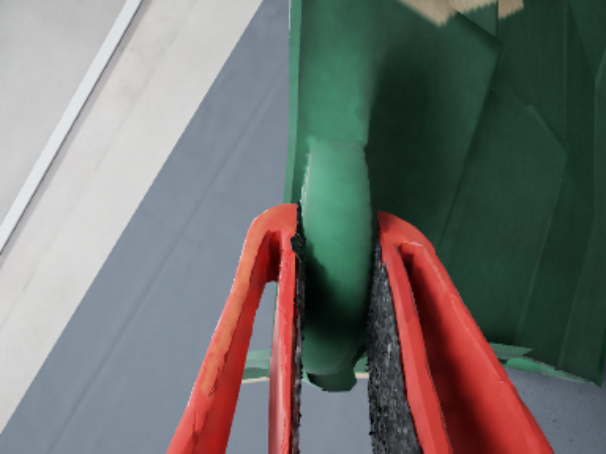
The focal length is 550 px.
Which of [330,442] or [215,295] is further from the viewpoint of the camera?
[215,295]

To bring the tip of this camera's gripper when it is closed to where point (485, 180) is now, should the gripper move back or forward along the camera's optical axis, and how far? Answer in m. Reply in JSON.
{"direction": "forward", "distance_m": 0.065}

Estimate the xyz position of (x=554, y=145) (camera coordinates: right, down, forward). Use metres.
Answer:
(0.093, -0.030, 0.205)

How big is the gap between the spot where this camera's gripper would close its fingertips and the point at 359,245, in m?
0.02

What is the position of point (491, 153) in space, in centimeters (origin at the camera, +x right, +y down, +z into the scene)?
(5.7, -2.2, 16.7)

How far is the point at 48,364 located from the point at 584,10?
0.68 metres

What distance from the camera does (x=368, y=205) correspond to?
0.292ft

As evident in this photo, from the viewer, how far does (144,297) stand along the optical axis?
0.63 meters

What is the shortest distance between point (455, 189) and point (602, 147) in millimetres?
200

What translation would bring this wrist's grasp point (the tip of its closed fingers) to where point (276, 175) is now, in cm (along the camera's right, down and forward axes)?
(-3.3, -5.8, 47.5)

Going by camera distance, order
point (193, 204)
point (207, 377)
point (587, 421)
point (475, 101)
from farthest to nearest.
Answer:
1. point (193, 204)
2. point (587, 421)
3. point (475, 101)
4. point (207, 377)

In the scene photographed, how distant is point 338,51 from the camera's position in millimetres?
105

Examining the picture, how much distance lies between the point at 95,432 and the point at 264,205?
0.32m

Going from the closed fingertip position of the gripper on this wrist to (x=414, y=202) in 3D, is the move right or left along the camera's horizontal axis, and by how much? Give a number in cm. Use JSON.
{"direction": "right", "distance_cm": 2.3}

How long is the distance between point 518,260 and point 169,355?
465 mm

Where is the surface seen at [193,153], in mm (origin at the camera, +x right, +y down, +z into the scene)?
(-131, -88, 652)

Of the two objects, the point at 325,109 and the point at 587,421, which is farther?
the point at 587,421

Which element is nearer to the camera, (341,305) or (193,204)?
(341,305)

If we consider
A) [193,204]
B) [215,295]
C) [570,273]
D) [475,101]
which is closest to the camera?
[475,101]

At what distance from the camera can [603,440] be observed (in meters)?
0.38

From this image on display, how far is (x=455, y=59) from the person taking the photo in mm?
137

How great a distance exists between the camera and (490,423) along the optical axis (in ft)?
0.21

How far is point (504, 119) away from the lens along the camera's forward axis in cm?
16.9

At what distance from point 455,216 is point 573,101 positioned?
0.411 ft

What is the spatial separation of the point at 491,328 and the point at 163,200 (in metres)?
0.52

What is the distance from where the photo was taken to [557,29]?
224 millimetres

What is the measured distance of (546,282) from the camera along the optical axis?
0.23m
